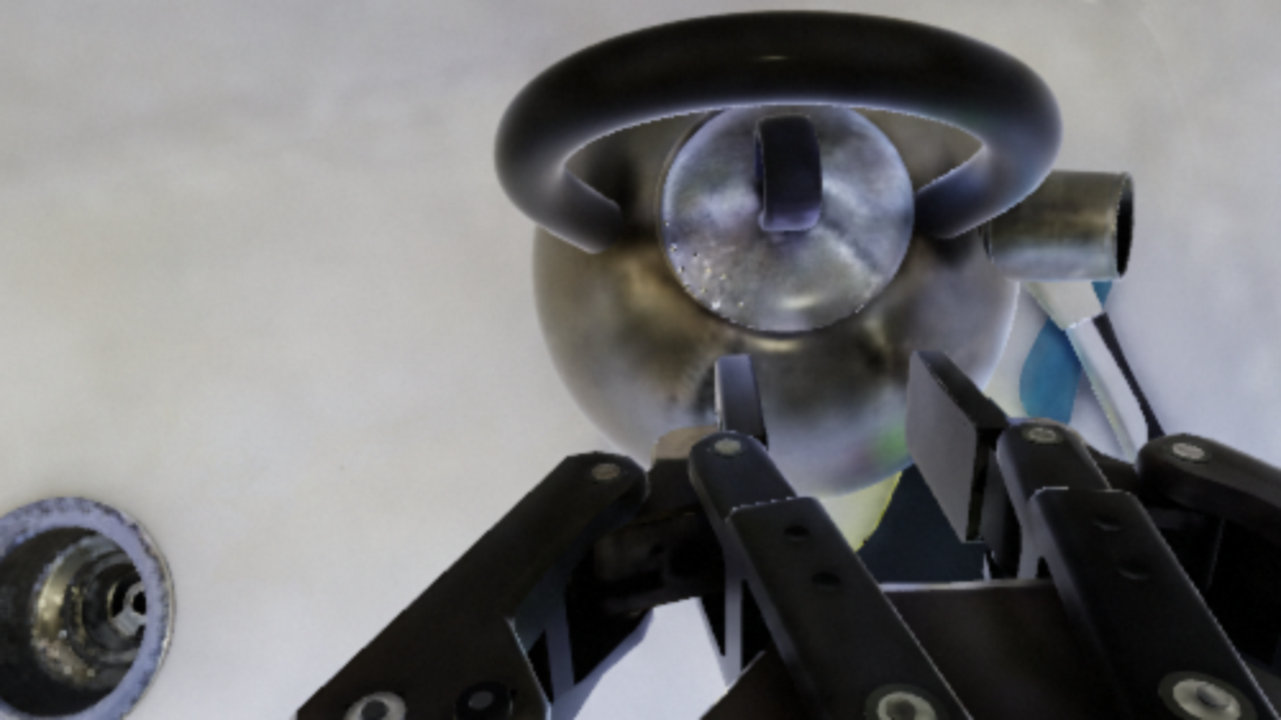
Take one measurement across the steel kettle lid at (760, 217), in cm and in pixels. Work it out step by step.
Actual size ≈ 7.5 cm
Edge pixels: (660, 217), (914, 217)
Size in pixels = 914 - 660 = 254 px
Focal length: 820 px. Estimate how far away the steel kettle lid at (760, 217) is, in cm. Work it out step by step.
Distance = focal length × actual size / size in pixels = 820 × 7.5 / 254 = 24.2 cm
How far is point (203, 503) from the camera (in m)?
0.38
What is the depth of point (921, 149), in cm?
25.4
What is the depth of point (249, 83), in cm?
36.6
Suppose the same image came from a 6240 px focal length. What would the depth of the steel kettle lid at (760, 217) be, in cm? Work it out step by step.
Distance = focal length × actual size / size in pixels = 6240 × 7.5 / 254 = 184.3 cm
